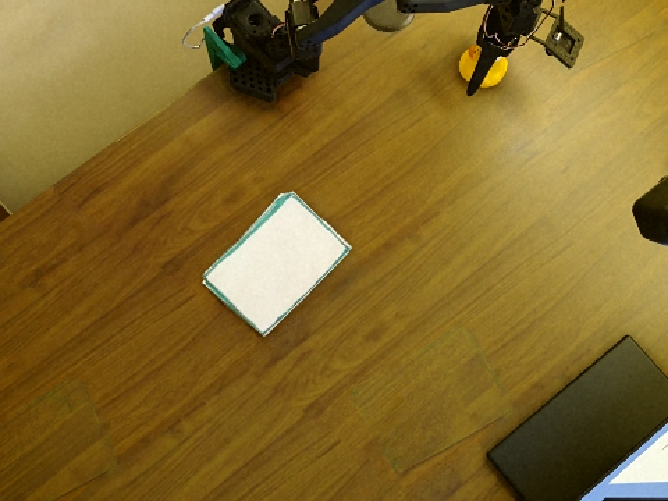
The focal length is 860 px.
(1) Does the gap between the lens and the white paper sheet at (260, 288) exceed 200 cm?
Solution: No
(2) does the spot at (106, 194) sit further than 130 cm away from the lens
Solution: No
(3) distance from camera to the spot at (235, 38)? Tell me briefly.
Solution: The distance from the camera to the spot at (235, 38) is 102.1 cm.
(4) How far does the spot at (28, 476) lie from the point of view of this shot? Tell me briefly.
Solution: From the lens, the spot at (28, 476) is about 91.7 cm away.
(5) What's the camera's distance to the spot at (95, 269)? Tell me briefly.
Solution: The distance between the lens and the spot at (95, 269) is 98.5 cm.
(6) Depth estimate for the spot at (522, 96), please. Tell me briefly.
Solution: The distance from the camera to the spot at (522, 96) is 108.2 cm.
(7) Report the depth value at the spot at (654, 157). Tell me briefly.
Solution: Along the camera's viewing axis, the spot at (654, 157) is 107.1 cm out.
